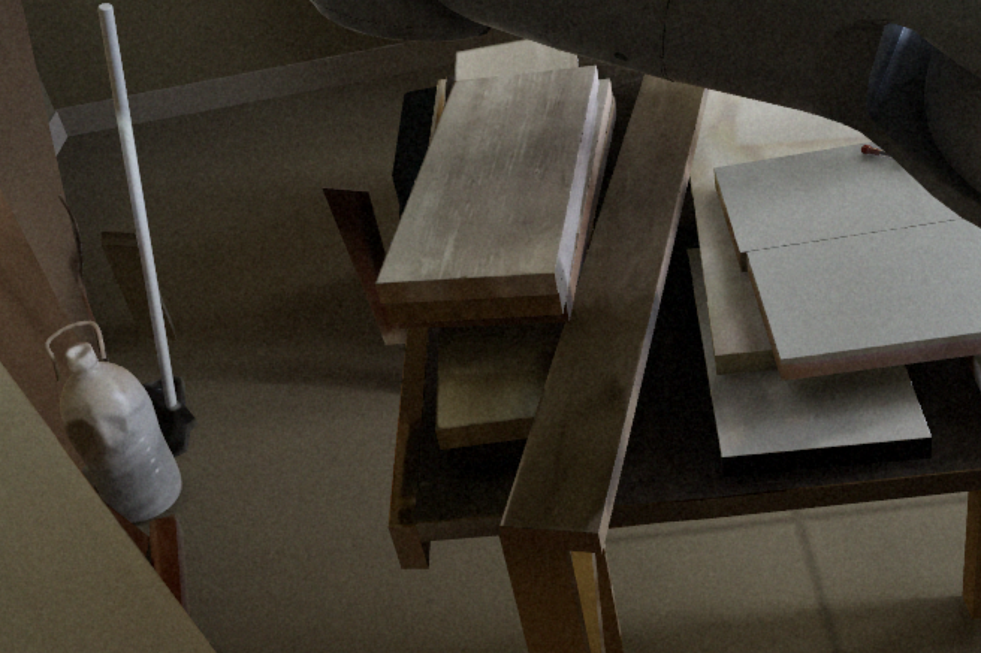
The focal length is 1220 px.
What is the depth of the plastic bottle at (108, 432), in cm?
212.1
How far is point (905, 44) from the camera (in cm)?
48.8
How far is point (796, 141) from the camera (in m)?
1.020
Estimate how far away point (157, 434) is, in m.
2.193
